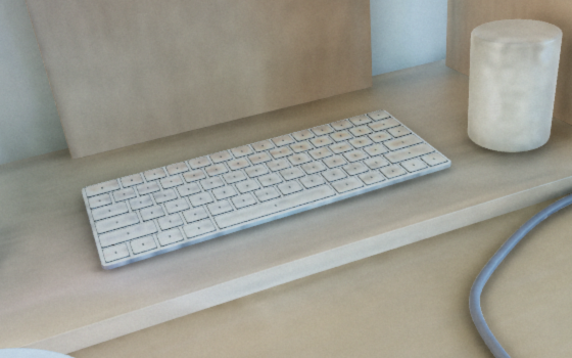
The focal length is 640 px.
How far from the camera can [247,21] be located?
58.1 centimetres

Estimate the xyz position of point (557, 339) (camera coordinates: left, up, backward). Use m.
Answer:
(-0.153, -0.090, -0.363)

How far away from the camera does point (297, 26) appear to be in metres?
0.601

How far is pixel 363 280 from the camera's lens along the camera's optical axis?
42.3 cm

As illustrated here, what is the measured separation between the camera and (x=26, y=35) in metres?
0.573

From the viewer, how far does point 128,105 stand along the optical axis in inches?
22.53

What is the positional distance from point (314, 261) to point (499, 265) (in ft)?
0.403

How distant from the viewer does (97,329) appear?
1.251 feet

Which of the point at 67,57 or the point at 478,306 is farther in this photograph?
the point at 67,57

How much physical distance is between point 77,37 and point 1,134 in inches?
5.58

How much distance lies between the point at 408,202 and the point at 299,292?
0.109m

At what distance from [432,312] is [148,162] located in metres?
0.285

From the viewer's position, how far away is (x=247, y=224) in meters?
0.450

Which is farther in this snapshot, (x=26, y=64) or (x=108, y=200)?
(x=26, y=64)

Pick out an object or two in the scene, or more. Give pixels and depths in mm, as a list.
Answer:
- grey cable (496, 348): 352 mm
- white keyboard (217, 200): 476 mm
- white jar (515, 119): 498 mm

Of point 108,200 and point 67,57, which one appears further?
point 67,57

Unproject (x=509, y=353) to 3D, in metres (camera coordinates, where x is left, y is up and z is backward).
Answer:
(-0.124, -0.097, -0.357)

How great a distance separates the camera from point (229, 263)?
41.9cm
